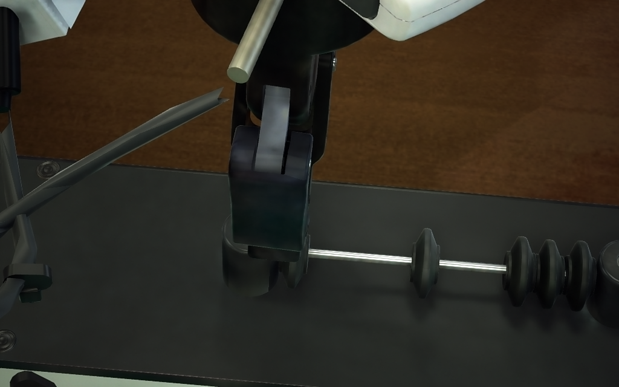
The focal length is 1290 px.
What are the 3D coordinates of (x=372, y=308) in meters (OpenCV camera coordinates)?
(0.029, 0.052, 0.581)

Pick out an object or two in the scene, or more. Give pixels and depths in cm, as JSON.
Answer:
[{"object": "black ridged disc", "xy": [579, 287], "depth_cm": 55.8}]

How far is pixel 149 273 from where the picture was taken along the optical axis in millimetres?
588

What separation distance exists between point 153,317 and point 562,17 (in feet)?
4.866

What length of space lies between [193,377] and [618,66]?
1.449 m

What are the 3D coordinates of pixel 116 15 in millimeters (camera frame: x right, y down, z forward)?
(-286, -264, 1911)

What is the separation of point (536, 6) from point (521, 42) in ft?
0.275

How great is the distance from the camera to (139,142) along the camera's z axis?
0.364m

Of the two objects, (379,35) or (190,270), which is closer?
(190,270)

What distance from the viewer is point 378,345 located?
56.9 centimetres

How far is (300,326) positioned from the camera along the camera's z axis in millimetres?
573

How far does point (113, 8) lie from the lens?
6.296ft

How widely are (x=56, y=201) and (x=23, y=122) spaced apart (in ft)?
3.927

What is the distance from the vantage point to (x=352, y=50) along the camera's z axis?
188.6 cm

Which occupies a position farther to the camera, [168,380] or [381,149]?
[381,149]

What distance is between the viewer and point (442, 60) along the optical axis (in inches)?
74.03

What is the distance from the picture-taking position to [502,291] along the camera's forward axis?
589mm

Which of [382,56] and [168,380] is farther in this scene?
[382,56]
